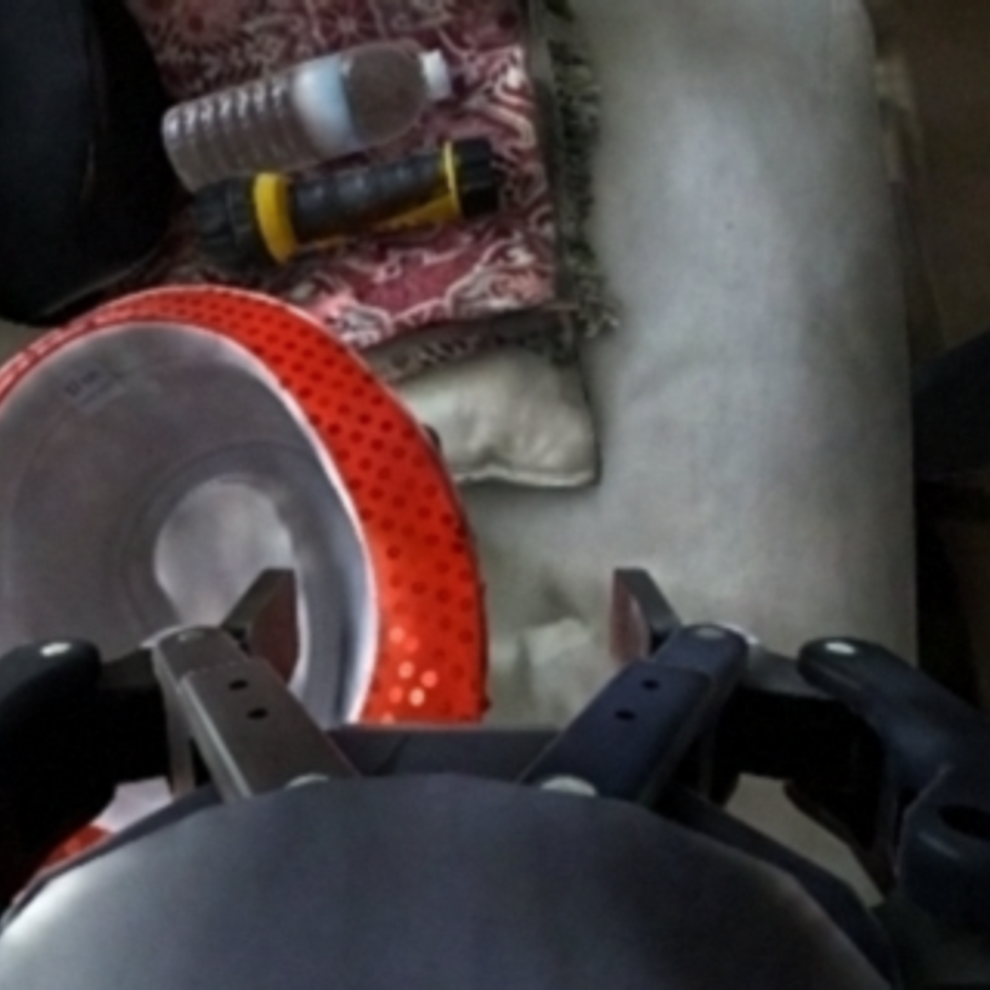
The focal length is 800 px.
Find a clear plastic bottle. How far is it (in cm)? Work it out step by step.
Position in the image: (273, 112)
Opposite edges: (170, 156), (423, 78)
Size in the image = √((423 - 170)² + (156 - 78)²) = 265 px
Real size ≈ 18.0 cm
Distance from the camera = focal length · real size / size in the image = 800 · 18.0 / 265 = 54.3 cm
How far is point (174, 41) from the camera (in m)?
0.565
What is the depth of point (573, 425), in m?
0.567
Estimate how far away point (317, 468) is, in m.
0.361
